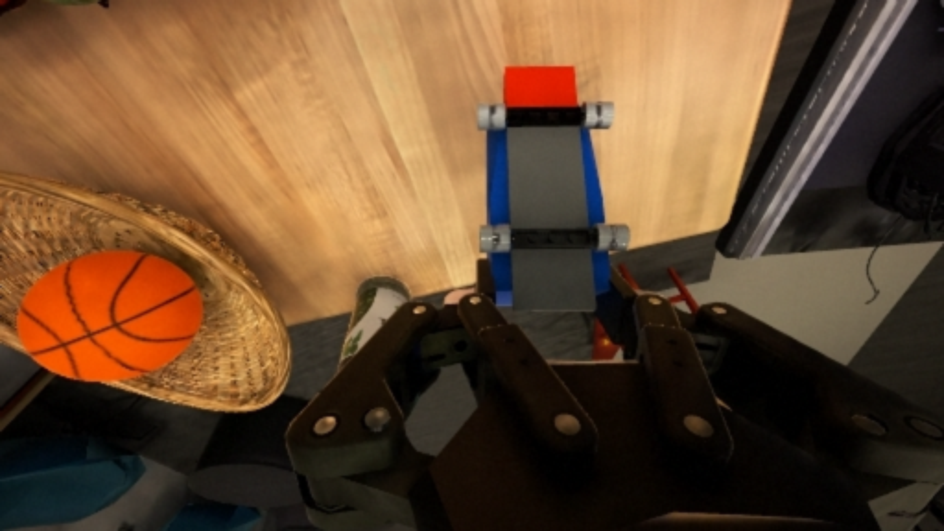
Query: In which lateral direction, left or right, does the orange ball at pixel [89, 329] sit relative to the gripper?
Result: left
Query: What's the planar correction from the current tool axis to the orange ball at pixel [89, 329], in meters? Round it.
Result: 0.26 to the left, 0.05 down
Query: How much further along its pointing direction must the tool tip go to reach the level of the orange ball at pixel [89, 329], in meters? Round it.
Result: 0.02
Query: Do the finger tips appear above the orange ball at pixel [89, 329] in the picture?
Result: yes
